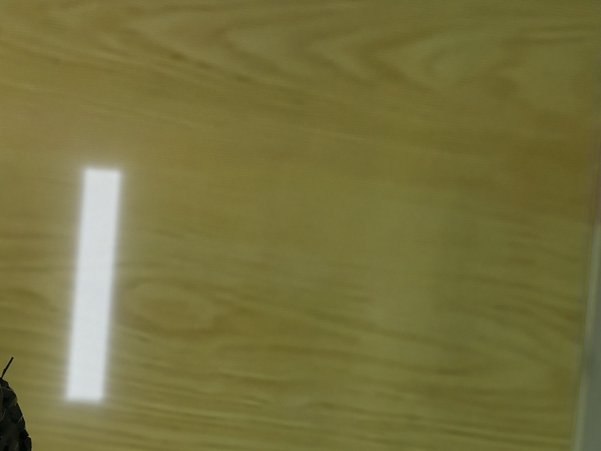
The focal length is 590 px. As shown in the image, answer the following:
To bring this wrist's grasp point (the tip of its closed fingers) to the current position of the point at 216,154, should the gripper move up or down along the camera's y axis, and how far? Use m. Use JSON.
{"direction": "up", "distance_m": 0.066}

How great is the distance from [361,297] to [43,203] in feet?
0.635

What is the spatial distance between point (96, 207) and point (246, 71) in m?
0.118

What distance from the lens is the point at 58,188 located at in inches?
13.39

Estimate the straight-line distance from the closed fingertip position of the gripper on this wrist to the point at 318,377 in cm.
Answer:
27.2

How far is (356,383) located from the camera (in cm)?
34.0

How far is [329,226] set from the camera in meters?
0.343

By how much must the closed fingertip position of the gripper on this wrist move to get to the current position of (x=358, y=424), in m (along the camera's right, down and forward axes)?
(0.029, 0.090, 0.264)

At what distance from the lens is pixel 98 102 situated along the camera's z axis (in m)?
0.342

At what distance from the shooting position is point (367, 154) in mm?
345

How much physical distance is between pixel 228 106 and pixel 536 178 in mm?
185

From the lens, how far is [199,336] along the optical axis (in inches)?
13.35

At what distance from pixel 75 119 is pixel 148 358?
0.146 meters

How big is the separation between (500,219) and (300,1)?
0.173 m

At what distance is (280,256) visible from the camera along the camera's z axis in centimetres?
34.2

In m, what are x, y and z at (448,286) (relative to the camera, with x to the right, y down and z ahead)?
(0.086, 0.035, 0.343)

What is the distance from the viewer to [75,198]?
0.340 metres

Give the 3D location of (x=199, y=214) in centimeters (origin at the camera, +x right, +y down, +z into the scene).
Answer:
(-5.9, -0.7, 34.1)

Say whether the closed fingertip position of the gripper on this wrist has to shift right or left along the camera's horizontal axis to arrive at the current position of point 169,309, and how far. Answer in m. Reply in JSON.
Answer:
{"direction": "left", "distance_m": 0.080}

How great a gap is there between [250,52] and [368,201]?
112 millimetres

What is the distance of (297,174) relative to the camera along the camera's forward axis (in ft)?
1.127

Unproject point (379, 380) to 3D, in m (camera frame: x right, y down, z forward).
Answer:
(0.046, 0.090, 0.341)
